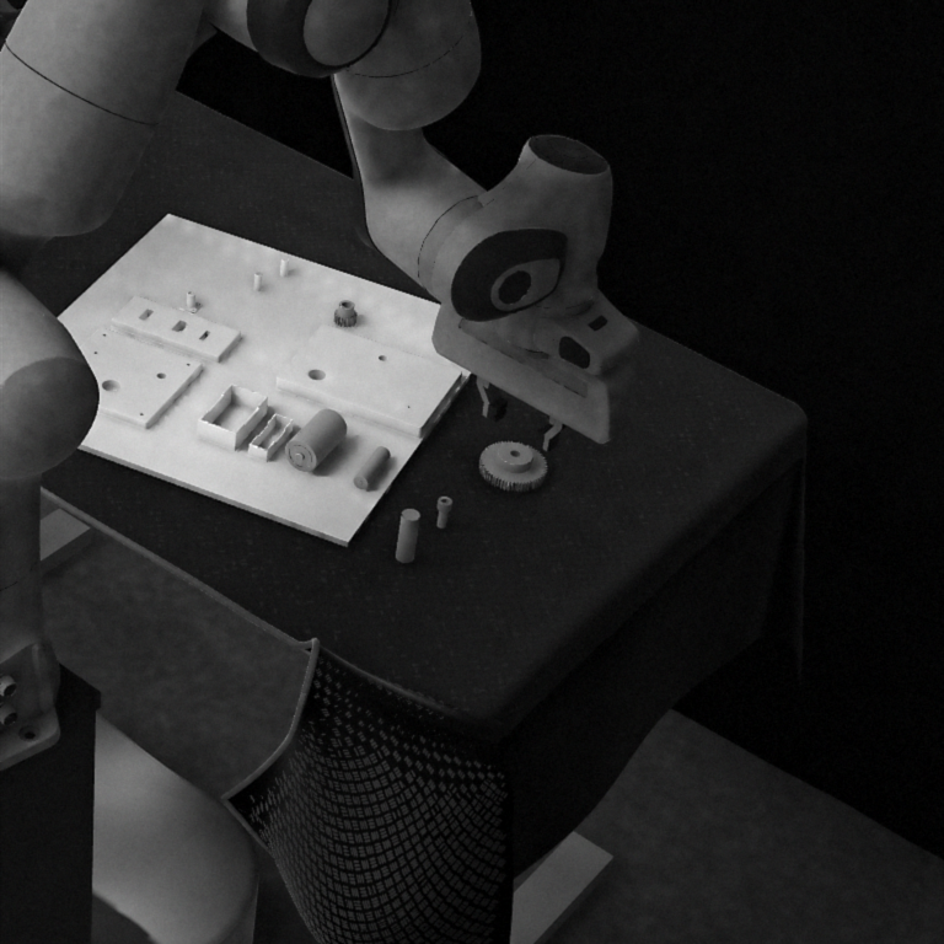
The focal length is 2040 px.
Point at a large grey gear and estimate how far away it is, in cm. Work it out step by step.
Pixel: (505, 457)
Edges: (479, 466), (546, 466)
Size in pixels = 546 - 479 = 67 px
Physical size: about 6.3 cm
Depth = focal length * physical size / size in pixels = 2040 * 6.3 / 67 = 191.8 cm
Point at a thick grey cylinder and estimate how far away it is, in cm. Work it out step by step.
Pixel: (318, 435)
Edges: (291, 465), (340, 415)
Size in pixels = sqrt((340 - 291)^2 + (465 - 415)^2) = 70 px
Physical size: about 6.6 cm
Depth = focal length * physical size / size in pixels = 2040 * 6.6 / 70 = 192.3 cm
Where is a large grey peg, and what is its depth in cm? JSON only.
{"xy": [408, 529], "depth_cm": 175.3}
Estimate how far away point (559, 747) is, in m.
1.81
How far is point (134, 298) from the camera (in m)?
2.01
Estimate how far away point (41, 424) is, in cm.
130.0
